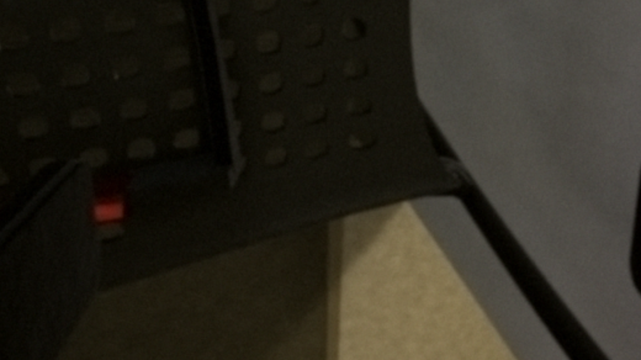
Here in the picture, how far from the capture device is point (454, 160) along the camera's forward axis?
0.484 meters

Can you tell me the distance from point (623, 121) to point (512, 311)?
0.230 metres

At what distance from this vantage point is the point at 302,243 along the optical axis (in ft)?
3.321

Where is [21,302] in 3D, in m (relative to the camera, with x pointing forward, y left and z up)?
(0.092, 0.036, -0.015)

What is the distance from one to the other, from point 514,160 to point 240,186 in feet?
0.852

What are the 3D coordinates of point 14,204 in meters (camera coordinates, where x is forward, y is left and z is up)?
(0.098, 0.039, -0.003)

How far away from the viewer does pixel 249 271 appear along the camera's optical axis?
1011mm

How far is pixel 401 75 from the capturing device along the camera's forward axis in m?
0.388

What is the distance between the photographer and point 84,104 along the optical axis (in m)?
0.339

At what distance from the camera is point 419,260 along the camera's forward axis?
1.098m

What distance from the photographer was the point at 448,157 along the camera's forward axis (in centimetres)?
48.9

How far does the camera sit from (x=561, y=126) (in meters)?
0.501

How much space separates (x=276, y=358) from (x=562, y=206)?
68.8cm

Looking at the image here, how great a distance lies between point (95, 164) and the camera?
85.1 cm

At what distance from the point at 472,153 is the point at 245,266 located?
1.492 feet

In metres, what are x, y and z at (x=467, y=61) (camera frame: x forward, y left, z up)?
(0.614, -0.124, 0.100)
